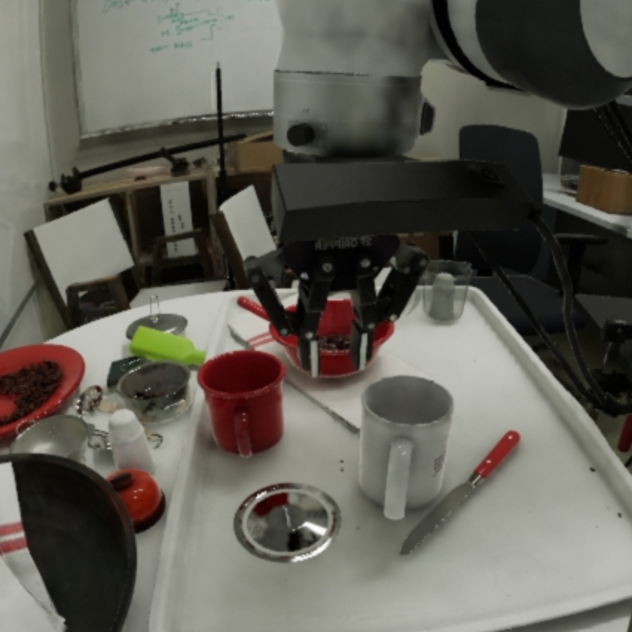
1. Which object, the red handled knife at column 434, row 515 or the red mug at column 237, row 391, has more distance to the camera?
I think the red mug.
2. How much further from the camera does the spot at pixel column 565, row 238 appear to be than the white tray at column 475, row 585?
My estimate is 1.336 metres.
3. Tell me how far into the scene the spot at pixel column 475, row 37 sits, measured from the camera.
Looks like 0.224 metres.
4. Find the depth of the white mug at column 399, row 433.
Its depth is about 0.386 metres.
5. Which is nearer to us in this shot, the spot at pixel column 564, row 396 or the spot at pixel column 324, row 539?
The spot at pixel column 324, row 539, it seems.
